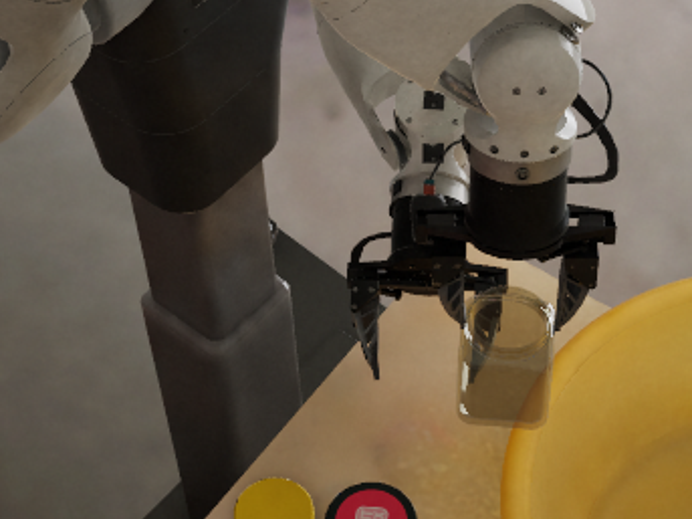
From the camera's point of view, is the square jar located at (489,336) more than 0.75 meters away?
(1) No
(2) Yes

2

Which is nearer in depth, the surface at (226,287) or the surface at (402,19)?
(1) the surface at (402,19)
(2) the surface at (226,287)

1

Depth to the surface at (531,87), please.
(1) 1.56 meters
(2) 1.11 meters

2

